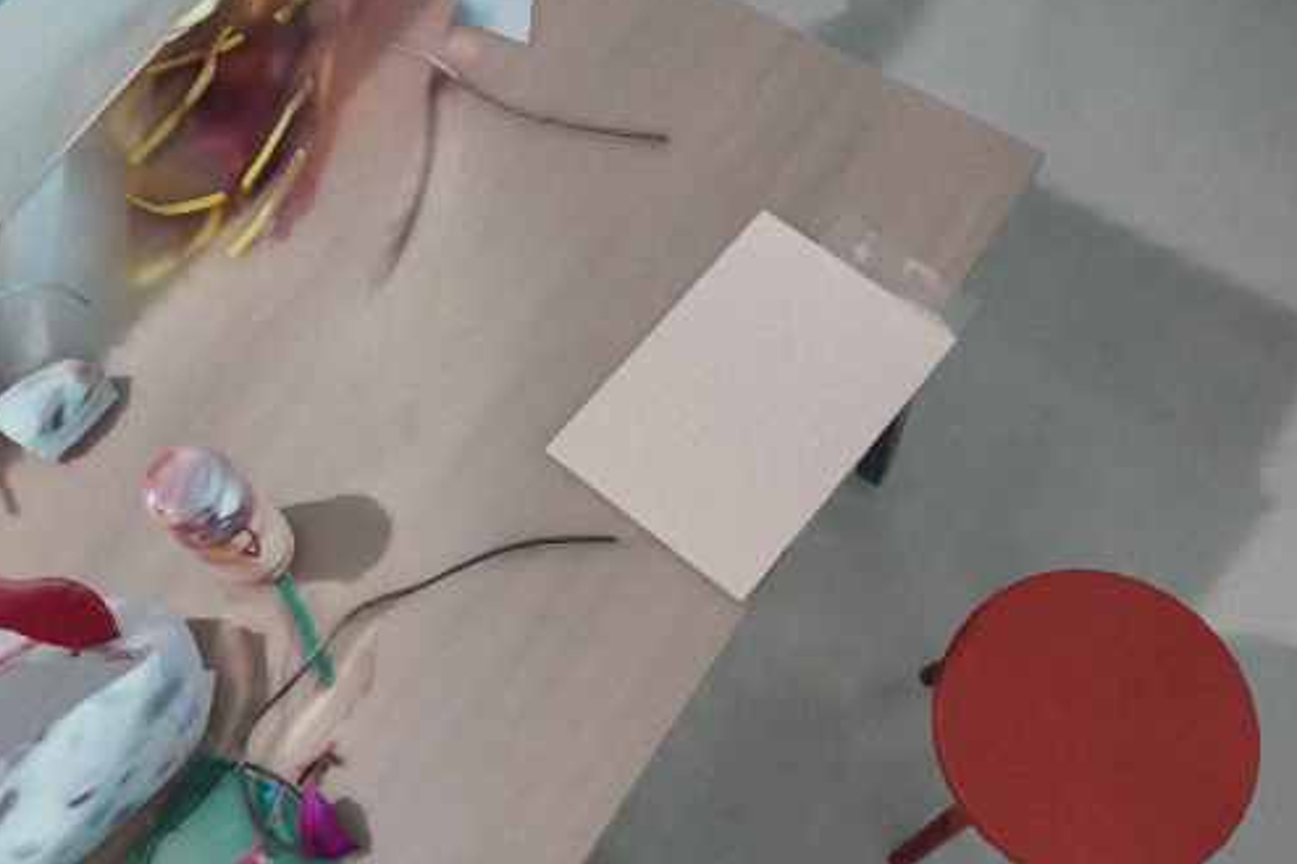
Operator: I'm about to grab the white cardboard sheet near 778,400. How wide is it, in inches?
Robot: 8.3 inches
